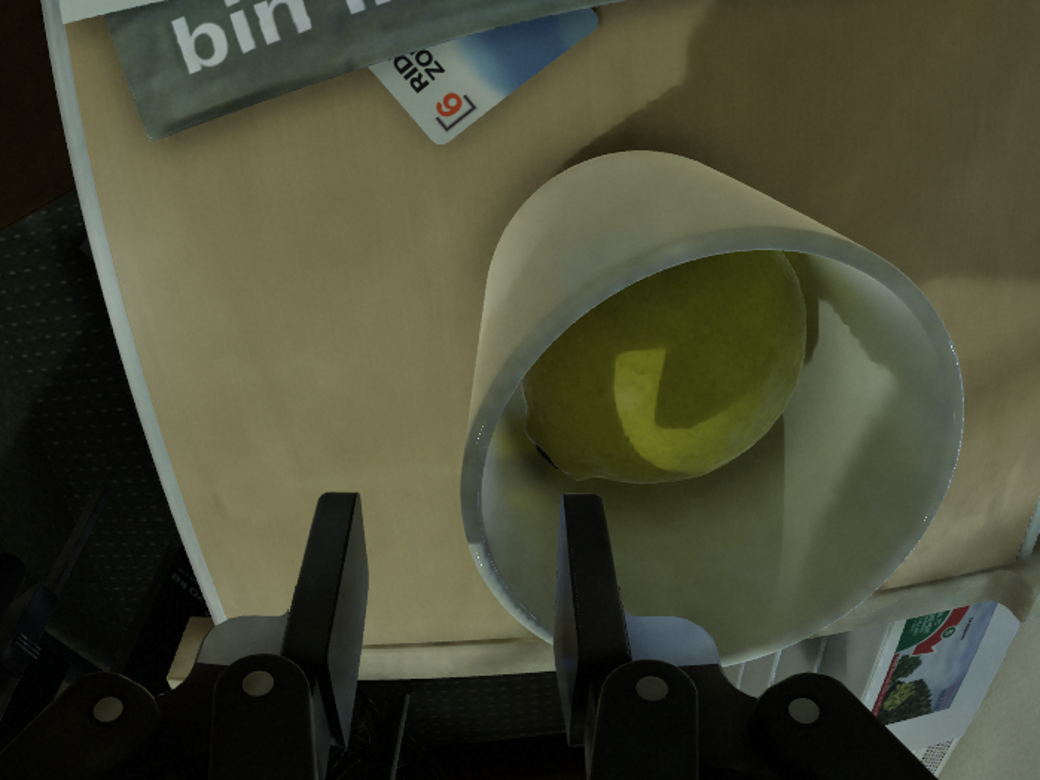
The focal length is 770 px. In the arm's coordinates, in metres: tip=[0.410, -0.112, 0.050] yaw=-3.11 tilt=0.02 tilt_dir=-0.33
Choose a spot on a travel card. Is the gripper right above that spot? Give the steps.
Travel card: pixel (436, 101)
Where the gripper would land: (470, 312)
Offset right in the picture ≈ -0.008 m
Offset up in the picture ≈ 0.060 m
Picture right, in the arm's axes = (cos(yaw), sin(yaw)) = (cos(-3.11), sin(-3.11)) = (-1.000, -0.032)
Picture up, in the arm's axes = (-sin(yaw), cos(yaw)) = (0.032, -1.000)
Move = offset right · picture right + offset up · picture up = -0.008 · (-1.000, -0.032) + 0.060 · (0.032, -1.000) = (0.010, -0.060) m
Goal = tip + move = (0.410, -0.112) + (0.010, -0.060) = (0.420, -0.172) m
Length of the move = √(0.010² + (-0.060)²) = 0.061 m
Lined up (within 0.02 m)? 0.061 ≥ 0.02, so no
